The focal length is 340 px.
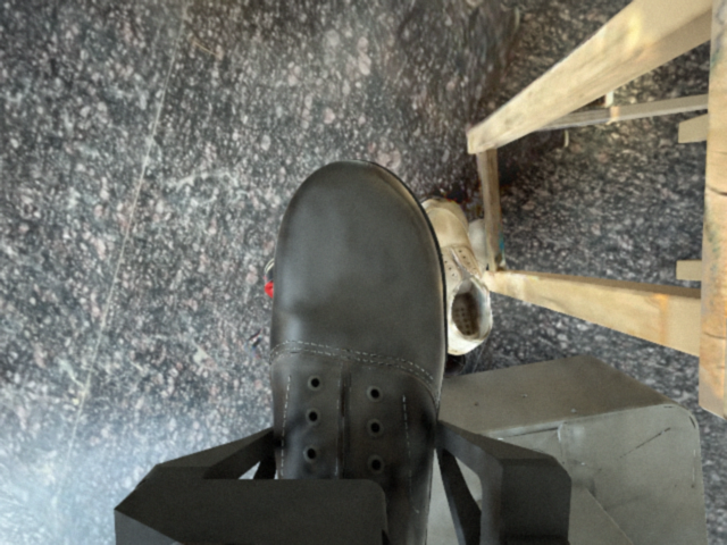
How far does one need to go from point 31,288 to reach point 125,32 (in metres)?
0.57

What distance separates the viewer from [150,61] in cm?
67.2

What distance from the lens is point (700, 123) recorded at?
24.34 inches

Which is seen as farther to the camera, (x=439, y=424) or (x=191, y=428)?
(x=191, y=428)

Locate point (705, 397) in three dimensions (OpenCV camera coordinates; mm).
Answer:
(206, 76, 204)

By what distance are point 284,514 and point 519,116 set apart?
514mm

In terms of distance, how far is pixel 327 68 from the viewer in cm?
66.5

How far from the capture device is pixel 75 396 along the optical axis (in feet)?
2.49

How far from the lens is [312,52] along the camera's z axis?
2.174 feet

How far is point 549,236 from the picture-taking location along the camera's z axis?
69.2 cm

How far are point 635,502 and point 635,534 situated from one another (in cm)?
5.3

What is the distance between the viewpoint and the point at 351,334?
6.05 inches

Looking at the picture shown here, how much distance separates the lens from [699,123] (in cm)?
62.0

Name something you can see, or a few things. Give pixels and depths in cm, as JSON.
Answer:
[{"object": "black leather shoe", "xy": [351, 414], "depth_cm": 14.4}]

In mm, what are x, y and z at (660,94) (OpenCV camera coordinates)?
(575, -344, 656)

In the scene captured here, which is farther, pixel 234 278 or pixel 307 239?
pixel 234 278

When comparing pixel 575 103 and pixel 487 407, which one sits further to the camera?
pixel 487 407

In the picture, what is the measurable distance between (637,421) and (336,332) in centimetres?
55.5
